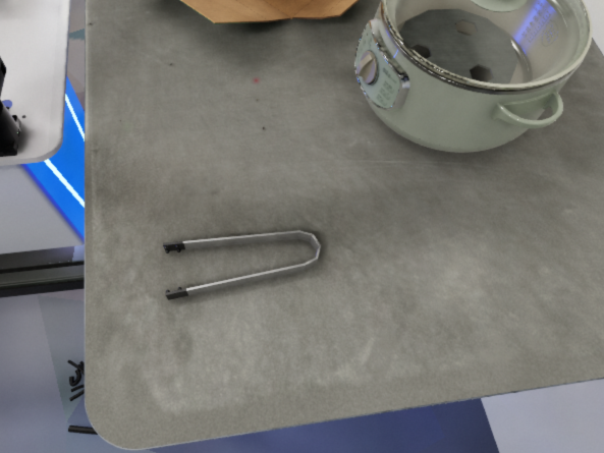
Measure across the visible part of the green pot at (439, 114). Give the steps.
Real size: about 23.7 cm
Opposite edges: (354, 58), (558, 119)
Size in the image = sqrt((558 - 354)^2 + (119 - 58)^2) = 213 px
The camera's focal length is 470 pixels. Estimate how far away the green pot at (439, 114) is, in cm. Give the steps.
Distance from the camera = focal length * real size / size in the image = 470 * 23.7 / 213 = 52.3 cm
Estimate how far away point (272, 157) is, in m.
0.63
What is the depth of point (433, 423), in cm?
116.7
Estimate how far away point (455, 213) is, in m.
0.59
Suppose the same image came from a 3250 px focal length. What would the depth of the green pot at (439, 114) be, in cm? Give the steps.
Distance from the camera = focal length * real size / size in the image = 3250 * 23.7 / 213 = 361.6 cm
